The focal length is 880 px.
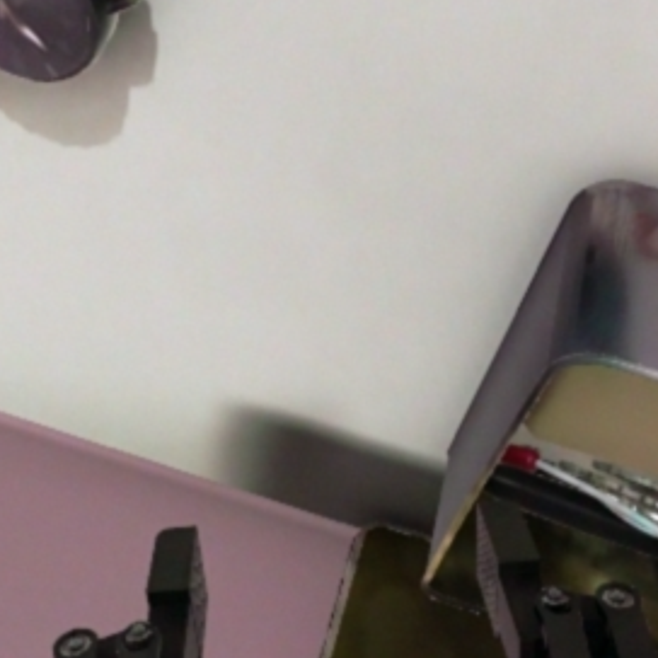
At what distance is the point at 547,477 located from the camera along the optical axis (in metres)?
0.28

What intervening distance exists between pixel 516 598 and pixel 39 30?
140 mm

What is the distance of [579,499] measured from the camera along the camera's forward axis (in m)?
0.27

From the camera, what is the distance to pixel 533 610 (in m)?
0.15

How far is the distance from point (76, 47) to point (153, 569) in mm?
102

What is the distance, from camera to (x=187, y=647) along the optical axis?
0.489 feet

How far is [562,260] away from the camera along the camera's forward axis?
0.599ft

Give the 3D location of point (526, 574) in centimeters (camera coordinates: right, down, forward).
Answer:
(3.5, 4.4, 15.7)

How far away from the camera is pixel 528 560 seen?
6.16 inches

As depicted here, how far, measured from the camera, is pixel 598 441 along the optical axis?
21.5cm

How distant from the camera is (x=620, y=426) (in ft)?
0.68

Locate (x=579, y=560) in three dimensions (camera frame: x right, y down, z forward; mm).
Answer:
(80, 73, 280)

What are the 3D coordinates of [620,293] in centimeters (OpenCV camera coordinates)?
(5.5, -0.7, 16.6)

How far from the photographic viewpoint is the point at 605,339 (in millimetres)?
160
